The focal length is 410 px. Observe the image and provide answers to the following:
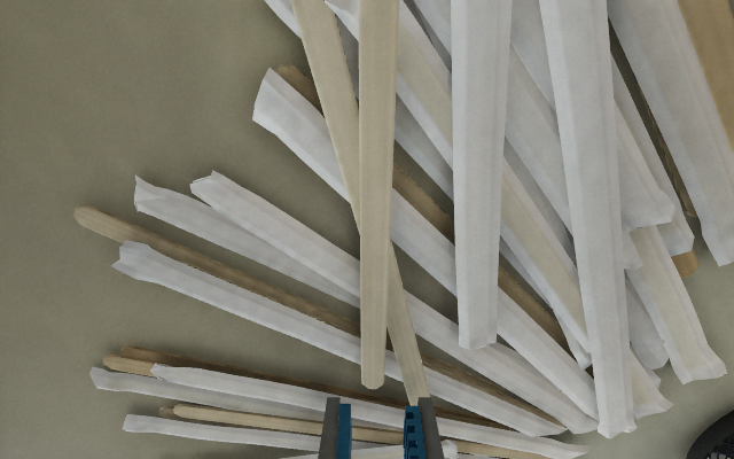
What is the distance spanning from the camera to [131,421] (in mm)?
149

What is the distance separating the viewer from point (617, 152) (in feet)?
0.277

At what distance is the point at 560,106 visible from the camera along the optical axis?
0.079 meters

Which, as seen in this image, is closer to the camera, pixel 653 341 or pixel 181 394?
pixel 653 341

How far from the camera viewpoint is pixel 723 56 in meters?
0.079

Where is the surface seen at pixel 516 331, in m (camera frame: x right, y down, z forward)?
(0.042, 0.028, 0.116)

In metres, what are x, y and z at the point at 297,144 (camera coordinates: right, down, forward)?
(-0.015, -0.018, 0.088)

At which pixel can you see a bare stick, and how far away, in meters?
(381, 93), 0.078 meters

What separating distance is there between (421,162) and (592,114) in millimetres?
34

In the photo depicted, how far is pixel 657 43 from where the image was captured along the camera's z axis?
0.077 m

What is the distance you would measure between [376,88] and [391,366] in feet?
0.274

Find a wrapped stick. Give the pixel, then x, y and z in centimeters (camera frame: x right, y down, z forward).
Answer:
[544,266], at (4.3, 0.9, 10.1)

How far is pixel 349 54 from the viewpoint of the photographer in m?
0.080

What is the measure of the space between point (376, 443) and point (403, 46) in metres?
0.141

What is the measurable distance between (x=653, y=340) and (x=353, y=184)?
0.098m

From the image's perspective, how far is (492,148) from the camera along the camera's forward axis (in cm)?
8.3

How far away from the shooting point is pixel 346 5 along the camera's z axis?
0.072 metres

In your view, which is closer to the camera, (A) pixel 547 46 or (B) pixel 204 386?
(A) pixel 547 46

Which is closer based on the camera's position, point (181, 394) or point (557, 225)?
point (557, 225)
